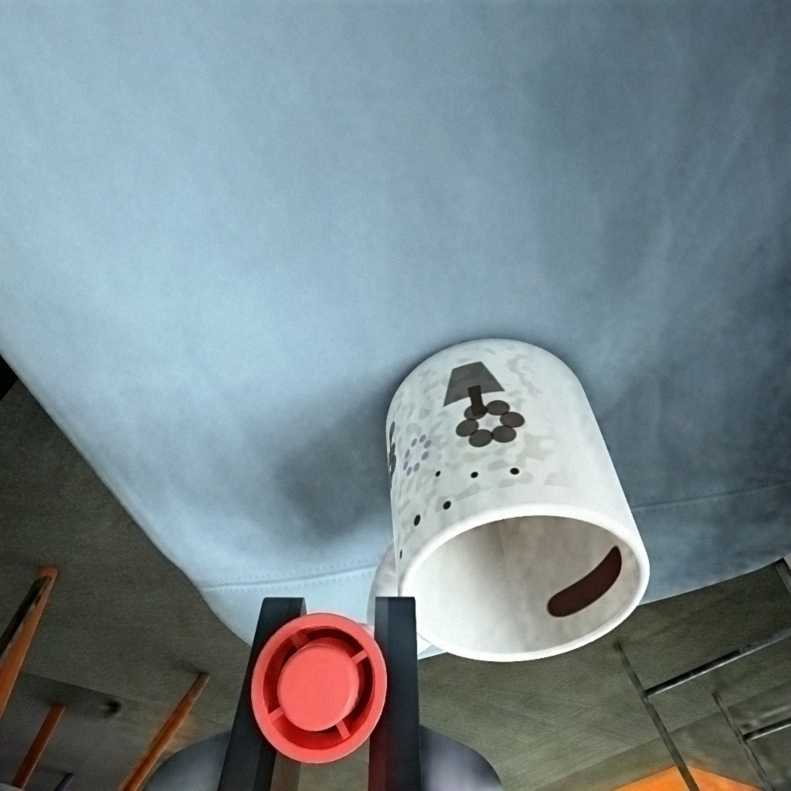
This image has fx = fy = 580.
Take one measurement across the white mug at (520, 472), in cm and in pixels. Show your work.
True size ≈ 13.0 cm
Endpoints: (500, 661), (534, 345)
Size in pixels = sqrt((534 - 500)^2 + (661 - 345)^2) = 318 px
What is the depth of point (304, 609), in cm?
11.0
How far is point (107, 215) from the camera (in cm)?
22.2
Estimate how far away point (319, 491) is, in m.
0.314
